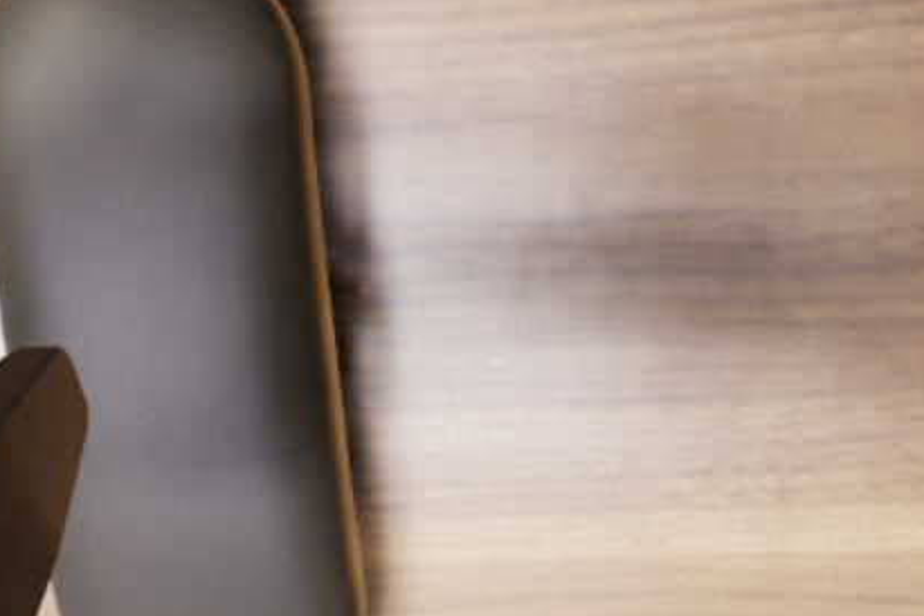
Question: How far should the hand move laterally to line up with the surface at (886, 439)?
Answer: 8.5cm to the right.

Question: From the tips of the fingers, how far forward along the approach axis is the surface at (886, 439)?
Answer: 8.9cm.

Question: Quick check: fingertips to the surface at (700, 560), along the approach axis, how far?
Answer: 7.6cm.

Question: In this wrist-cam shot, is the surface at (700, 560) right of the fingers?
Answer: Yes.

